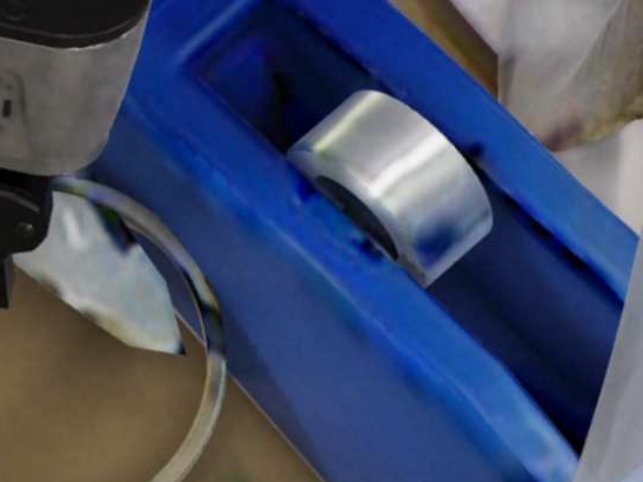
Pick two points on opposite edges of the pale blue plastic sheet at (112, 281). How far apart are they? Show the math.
Real size ≈ 2.3 cm
Endpoints: (88, 317), (139, 244)
Size in the image = √((139 − 88)² + (317 − 244)²) = 89 px
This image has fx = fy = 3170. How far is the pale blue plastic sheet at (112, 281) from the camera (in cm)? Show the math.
Depth = focal length × real size ÷ size in the image = 3170 × 2.3 ÷ 89 = 81.9 cm
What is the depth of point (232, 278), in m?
0.765
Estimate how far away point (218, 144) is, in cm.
74.7
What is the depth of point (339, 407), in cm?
75.8
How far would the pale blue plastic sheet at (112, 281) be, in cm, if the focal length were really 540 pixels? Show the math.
Depth = focal length × real size ÷ size in the image = 540 × 2.3 ÷ 89 = 14.0 cm
